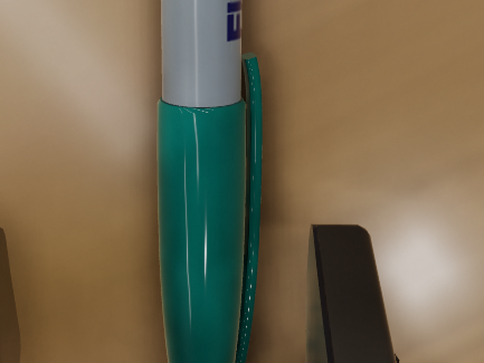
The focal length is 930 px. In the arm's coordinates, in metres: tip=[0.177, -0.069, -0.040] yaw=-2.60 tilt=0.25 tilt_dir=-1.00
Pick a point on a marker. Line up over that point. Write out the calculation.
Marker: pixel (211, 57)
Where the gripper would land: (168, 249)
Error right in the image ≈ 0.007 m
Error up in the image ≈ 0.026 m
Image right, in the arm's axes = (cos(yaw), sin(yaw)) = (cos(-2.60), sin(-2.60)) = (-0.857, -0.516)
Image up, in the arm's axes = (-sin(yaw), cos(yaw)) = (0.516, -0.857)
Move = error right * image right + error up * image up = 0.007 * (-0.857, -0.516) + 0.026 * (0.516, -0.857) = (0.007, -0.026) m
Goal = tip + move = (0.177, -0.069) + (0.007, -0.026) = (0.184, -0.095) m
Length of the move = sqrt(0.007^2 + (-0.026)^2) = 0.027 m
Already lined up (within 0.02 m)? 0.027 >= 0.02, so no
